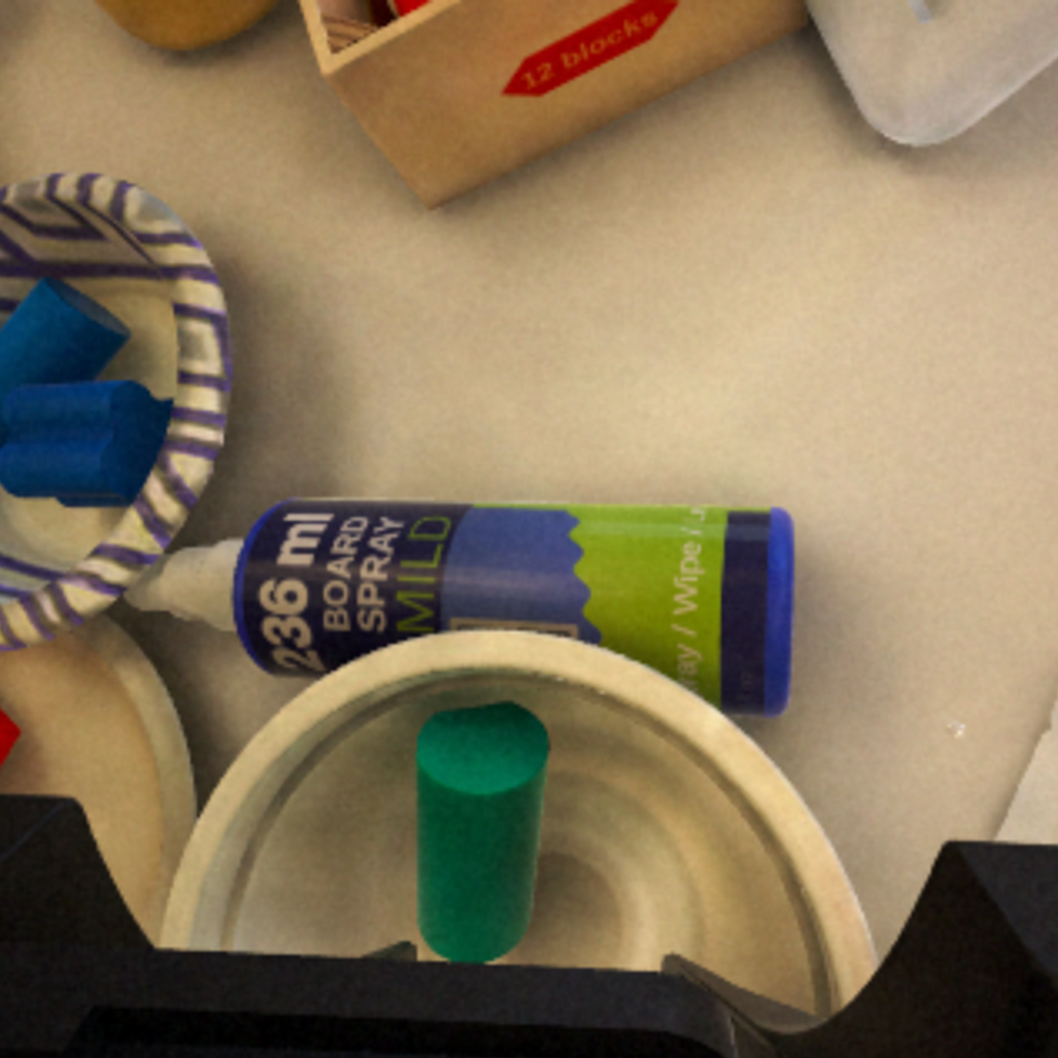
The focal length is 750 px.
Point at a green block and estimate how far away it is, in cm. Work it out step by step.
Pixel: (475, 782)
Edge pixels: (418, 832), (539, 832)
Size in the image = 539 - 418 = 121 px
True size ~ 2.7 cm
Distance = focal length * true size / size in the image = 750 * 2.7 / 121 = 16.7 cm
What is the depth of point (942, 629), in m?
0.194
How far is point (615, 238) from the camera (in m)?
0.231
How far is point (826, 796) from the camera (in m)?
0.195
